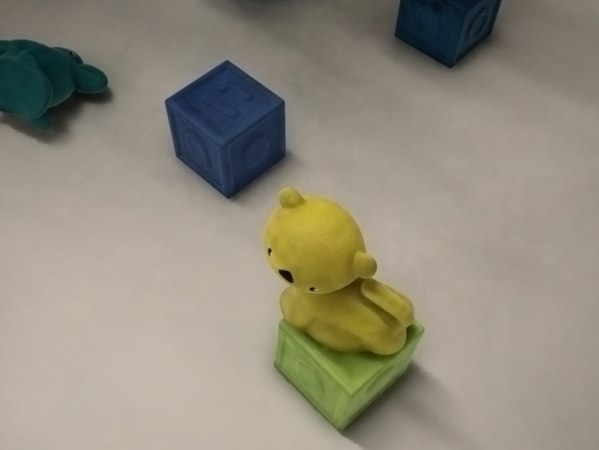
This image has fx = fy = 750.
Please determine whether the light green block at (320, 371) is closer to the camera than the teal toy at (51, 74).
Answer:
yes
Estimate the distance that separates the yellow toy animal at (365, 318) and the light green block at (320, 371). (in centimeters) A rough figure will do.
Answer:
~5 cm
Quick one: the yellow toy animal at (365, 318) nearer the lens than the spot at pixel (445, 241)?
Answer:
yes
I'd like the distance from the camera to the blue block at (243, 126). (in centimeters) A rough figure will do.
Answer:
~45 cm
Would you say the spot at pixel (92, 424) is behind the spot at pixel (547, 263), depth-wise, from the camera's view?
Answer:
no
